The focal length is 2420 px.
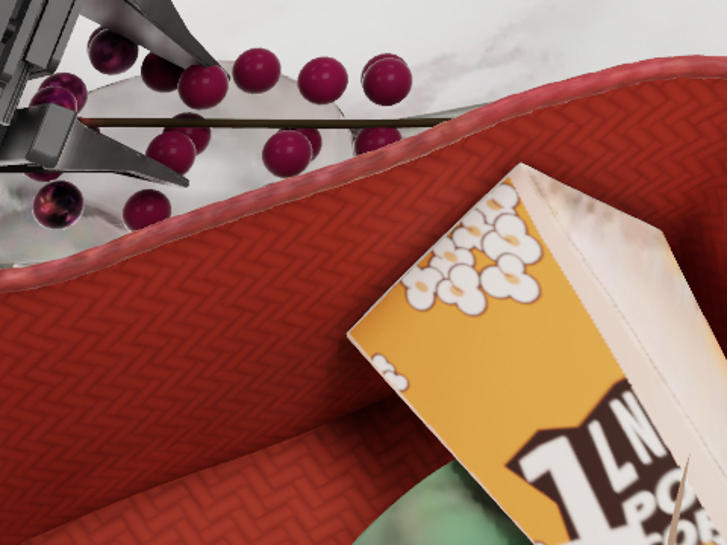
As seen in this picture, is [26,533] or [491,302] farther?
[26,533]

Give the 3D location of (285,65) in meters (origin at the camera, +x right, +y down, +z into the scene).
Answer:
(-0.034, -0.089, 1.046)

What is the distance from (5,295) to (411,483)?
218mm

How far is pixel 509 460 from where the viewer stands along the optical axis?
83.6 centimetres

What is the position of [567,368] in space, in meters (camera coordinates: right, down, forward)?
(0.070, 0.033, 0.833)

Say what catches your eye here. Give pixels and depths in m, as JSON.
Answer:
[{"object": "dark red fruits", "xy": [173, 144], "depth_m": 0.903}]

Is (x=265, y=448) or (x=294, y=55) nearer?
(x=265, y=448)

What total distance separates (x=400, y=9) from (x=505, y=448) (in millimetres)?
291

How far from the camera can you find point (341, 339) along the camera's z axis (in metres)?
0.899

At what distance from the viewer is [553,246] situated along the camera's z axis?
2.777 feet

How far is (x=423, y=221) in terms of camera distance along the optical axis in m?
0.861

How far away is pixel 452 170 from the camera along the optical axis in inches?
33.35

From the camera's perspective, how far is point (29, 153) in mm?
803

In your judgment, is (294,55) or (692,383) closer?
(692,383)

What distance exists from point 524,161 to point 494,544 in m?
0.137

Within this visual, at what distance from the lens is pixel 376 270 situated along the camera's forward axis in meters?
0.871

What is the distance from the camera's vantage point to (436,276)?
2.849 ft

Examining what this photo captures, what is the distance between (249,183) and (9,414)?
0.664ft
